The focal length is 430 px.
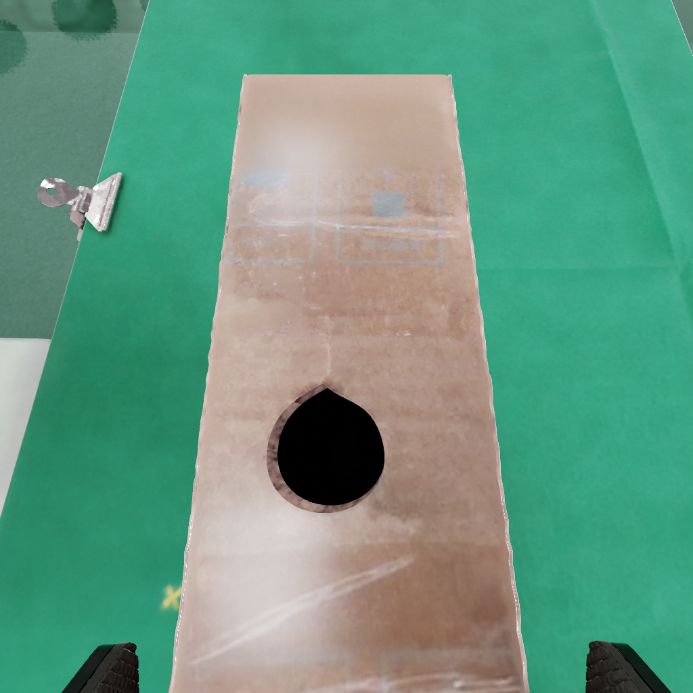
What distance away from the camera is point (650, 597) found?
0.28 m

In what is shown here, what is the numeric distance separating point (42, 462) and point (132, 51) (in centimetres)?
175.2

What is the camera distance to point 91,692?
6.2 cm

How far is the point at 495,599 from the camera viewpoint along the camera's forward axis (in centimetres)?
6.6

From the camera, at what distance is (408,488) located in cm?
7.1

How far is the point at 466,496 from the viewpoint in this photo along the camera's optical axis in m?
0.07

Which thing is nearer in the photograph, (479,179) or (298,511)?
(298,511)

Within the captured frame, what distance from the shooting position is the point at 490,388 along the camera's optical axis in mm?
77

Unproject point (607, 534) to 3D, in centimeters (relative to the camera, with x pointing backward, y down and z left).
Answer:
(-29.2, 12.7, -17.6)

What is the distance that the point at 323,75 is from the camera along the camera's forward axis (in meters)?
0.11

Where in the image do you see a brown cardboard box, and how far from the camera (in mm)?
[329,411], 116 mm

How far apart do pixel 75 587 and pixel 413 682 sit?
12.07 inches

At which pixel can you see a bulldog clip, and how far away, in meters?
[101, 200], 0.388 meters

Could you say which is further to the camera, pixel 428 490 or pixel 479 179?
pixel 479 179

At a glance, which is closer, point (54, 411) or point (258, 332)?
point (258, 332)

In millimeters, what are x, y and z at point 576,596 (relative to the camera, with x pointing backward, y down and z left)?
(-279, 162, -149)

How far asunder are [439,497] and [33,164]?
1724mm

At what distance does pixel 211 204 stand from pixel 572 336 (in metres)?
0.33

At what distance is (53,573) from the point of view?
28.3 cm
